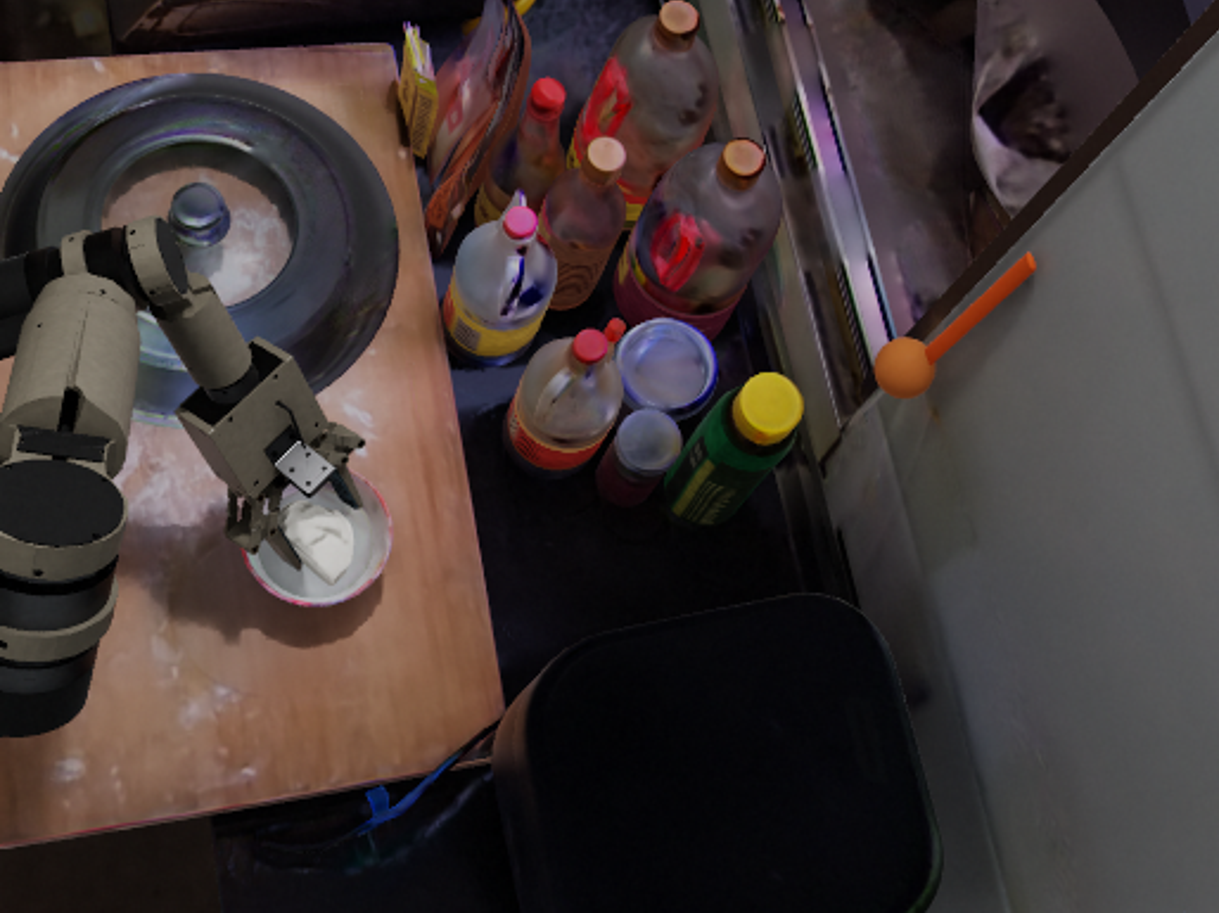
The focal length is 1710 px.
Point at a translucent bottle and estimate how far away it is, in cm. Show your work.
Pixel: (506, 314)
Edge pixels: (455, 263), (552, 295)
Size in pixels = √((552 - 455)² + (295 - 263)²) = 102 px
Actual size ≈ 8.4 cm
Distance from the camera = focal length · actual size / size in pixels = 1710 · 8.4 / 102 = 140.8 cm
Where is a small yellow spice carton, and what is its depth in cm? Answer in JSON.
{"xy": [416, 81], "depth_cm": 148.8}
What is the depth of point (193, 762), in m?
1.332
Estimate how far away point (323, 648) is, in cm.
138.9
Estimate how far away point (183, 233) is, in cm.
142.7
